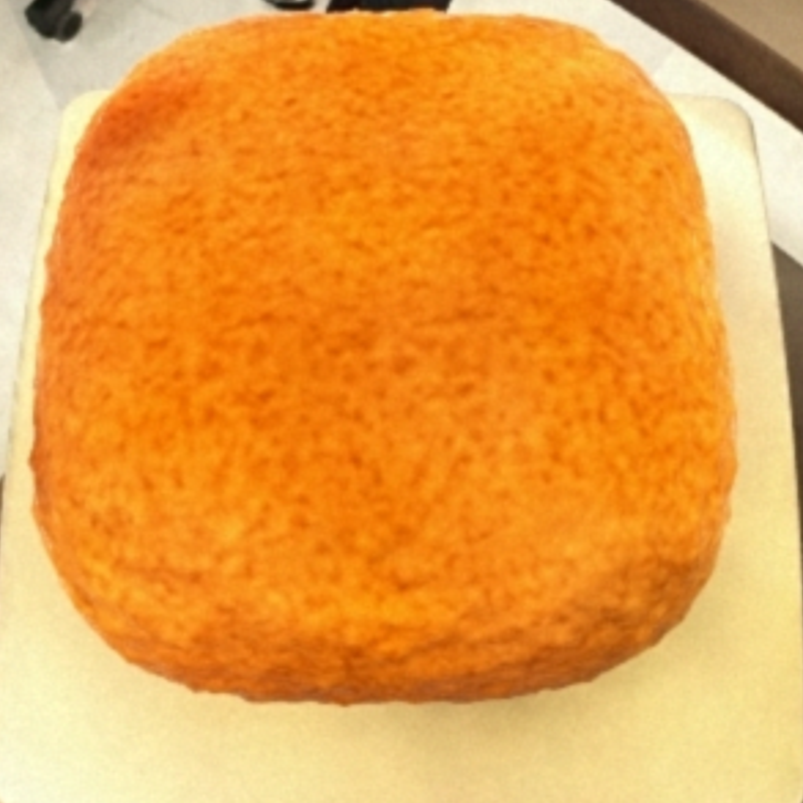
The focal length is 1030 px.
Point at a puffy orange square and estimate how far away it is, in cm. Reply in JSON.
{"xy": [478, 374], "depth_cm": 11.6}
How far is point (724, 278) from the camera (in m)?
0.191
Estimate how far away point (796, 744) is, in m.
0.173
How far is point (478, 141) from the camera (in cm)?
12.5
